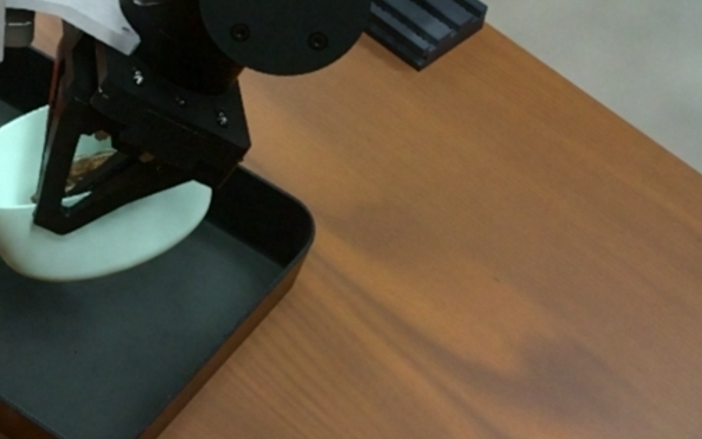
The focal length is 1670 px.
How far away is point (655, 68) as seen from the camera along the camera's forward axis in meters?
2.17

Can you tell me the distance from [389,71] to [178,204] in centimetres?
28.4

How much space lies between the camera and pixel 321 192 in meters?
0.92

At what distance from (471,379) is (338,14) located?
0.34 meters

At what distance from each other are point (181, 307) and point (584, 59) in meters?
1.39

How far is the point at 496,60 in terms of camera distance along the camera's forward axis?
1.00 m

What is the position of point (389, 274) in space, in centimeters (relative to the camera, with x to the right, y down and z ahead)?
(2.1, 2.9, 88.5)

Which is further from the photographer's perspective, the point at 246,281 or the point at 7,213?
the point at 246,281

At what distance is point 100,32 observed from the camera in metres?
0.63

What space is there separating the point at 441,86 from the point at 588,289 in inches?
6.37

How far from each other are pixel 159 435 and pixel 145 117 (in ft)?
0.72

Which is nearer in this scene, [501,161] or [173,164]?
[173,164]

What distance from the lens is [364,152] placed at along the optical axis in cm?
94.0

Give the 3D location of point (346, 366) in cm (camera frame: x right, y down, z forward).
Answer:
(-0.2, 7.4, 84.2)

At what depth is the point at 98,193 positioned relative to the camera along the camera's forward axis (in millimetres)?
696

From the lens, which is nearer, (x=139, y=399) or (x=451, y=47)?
(x=139, y=399)

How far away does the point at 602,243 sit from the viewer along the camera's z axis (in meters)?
0.92

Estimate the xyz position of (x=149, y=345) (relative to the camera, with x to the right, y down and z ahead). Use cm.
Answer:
(-10.0, 6.2, 82.9)

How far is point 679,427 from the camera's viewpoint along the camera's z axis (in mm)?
846

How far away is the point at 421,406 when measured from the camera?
0.83 m

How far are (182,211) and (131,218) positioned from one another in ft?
0.09

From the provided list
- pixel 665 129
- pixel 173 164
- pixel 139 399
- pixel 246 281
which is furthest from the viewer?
pixel 665 129

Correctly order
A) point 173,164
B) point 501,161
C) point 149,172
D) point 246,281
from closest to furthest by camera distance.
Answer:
1. point 173,164
2. point 149,172
3. point 246,281
4. point 501,161
